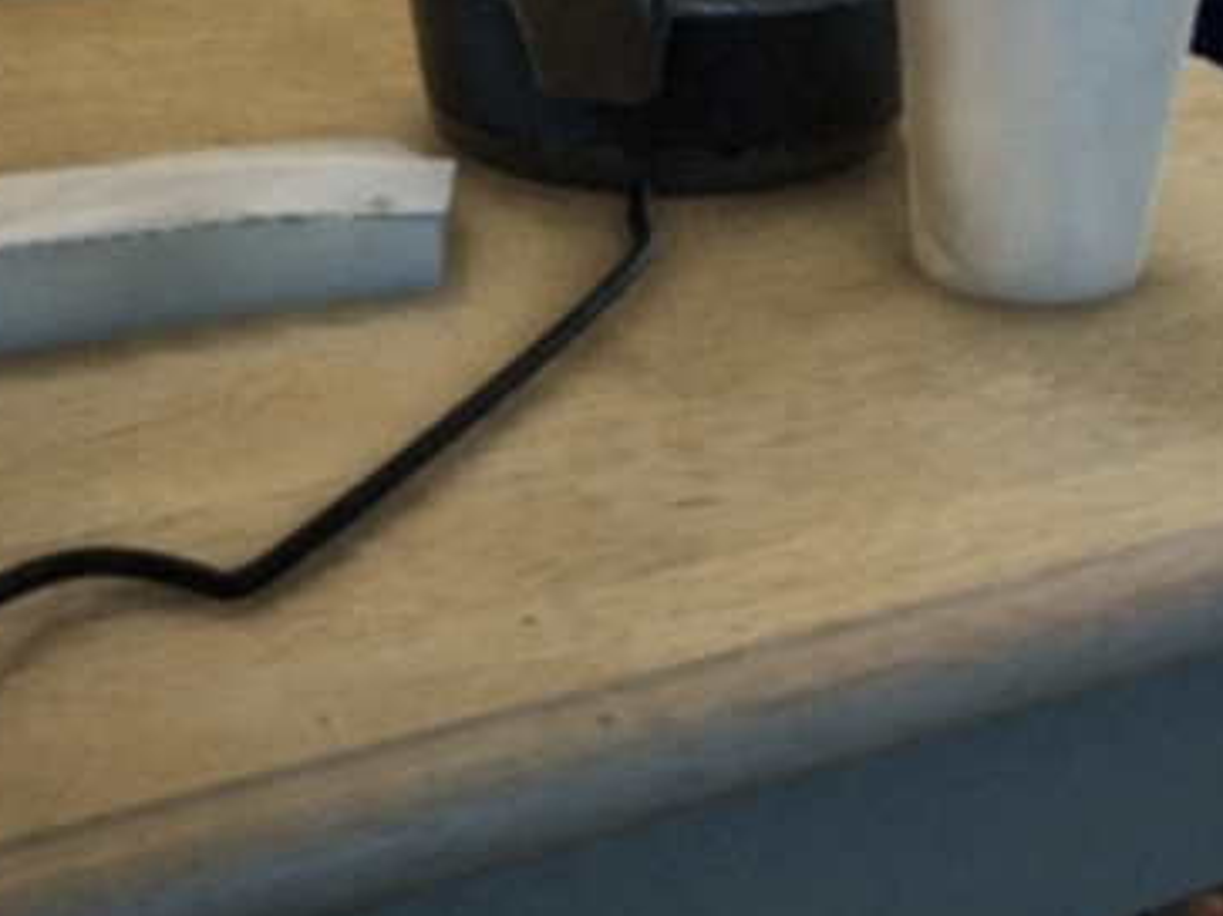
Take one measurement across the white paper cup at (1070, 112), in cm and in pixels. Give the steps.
Real size ≈ 6.8 cm
Endpoints: (903, 100), (1171, 120)
Size in the image = √((1171 − 903)² + (120 − 100)²) = 269 px
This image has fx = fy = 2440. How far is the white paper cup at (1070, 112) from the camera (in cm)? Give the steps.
Depth = focal length × real size ÷ size in the image = 2440 × 6.8 ÷ 269 = 61.7 cm
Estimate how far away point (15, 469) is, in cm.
50.4
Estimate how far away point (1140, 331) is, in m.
0.606
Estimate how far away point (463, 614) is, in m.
0.460
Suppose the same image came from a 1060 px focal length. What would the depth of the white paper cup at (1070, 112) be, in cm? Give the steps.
Depth = focal length × real size ÷ size in the image = 1060 × 6.8 ÷ 269 = 26.8 cm
